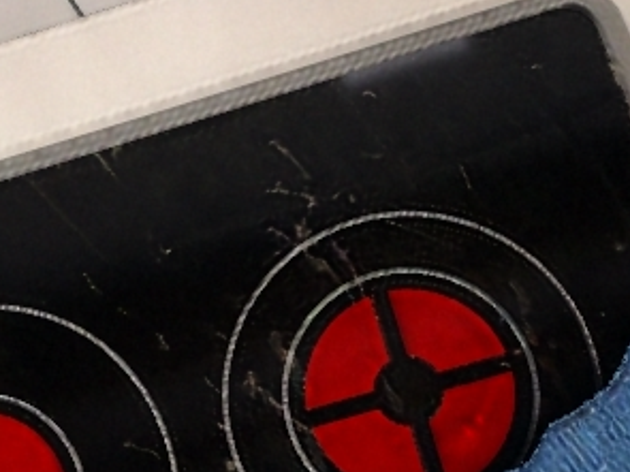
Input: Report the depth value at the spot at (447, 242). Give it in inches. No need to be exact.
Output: 9
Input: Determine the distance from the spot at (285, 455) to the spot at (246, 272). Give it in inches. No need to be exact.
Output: 2
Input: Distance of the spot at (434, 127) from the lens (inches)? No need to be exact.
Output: 10
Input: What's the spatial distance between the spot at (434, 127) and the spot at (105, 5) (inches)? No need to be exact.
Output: 4
